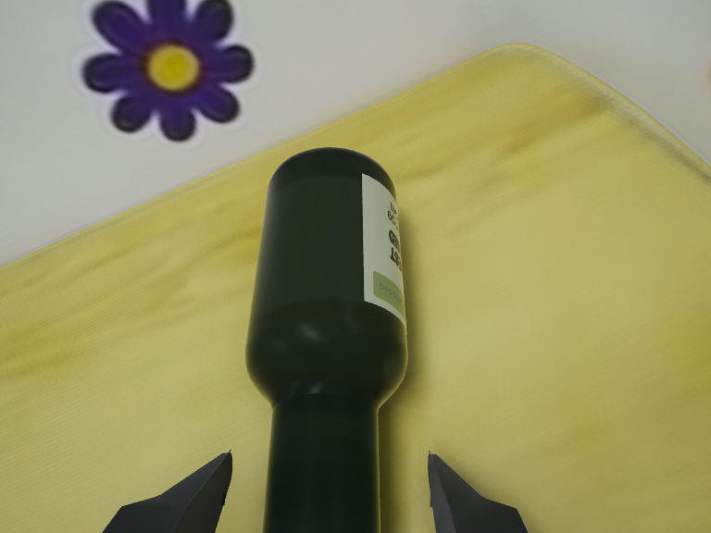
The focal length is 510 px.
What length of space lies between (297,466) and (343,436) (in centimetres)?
1.3

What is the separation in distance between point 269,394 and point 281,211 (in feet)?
0.182

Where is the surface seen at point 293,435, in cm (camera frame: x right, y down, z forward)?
(-1.5, 4.0, 12.1)

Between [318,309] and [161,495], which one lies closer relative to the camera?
[161,495]

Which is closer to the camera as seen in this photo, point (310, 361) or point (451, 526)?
point (451, 526)

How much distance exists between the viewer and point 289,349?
0.127 m

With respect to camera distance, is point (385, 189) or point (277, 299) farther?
point (385, 189)

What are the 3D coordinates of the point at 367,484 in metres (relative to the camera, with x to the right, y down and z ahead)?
(0.003, 0.051, 0.118)

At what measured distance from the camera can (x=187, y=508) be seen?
9.3cm

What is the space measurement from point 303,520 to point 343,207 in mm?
84

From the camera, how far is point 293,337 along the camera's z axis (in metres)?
0.127

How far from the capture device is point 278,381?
130 mm

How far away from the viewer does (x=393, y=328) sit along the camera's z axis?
0.449 ft

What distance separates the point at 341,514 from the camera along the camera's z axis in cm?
11.0

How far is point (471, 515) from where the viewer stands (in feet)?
0.298

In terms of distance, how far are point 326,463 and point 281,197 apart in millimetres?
82

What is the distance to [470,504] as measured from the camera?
0.311ft
